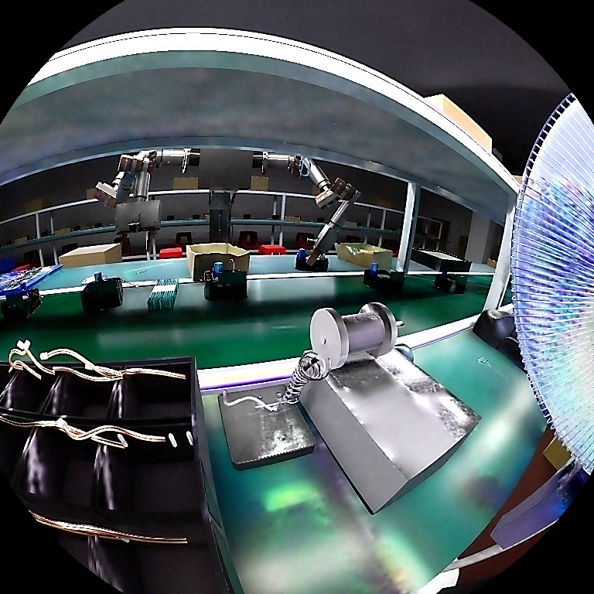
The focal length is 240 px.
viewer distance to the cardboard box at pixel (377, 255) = 38.7 inches
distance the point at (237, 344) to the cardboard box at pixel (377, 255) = 31.0 inches
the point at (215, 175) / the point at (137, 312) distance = 35.4 inches
